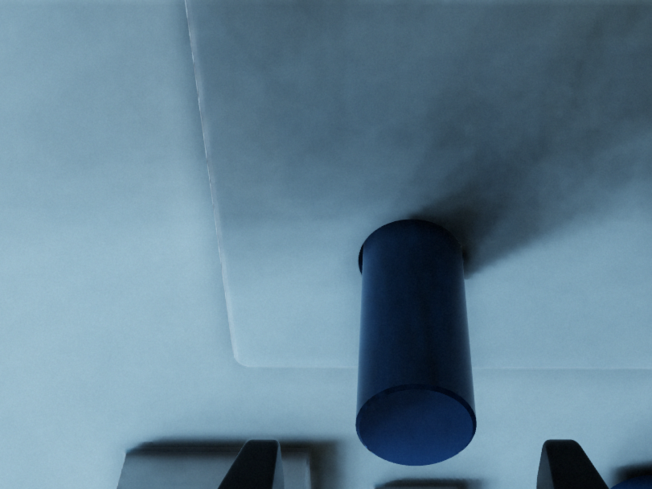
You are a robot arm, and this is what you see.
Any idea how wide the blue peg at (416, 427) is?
approximately 15 mm
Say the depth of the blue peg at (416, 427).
approximately 129 mm
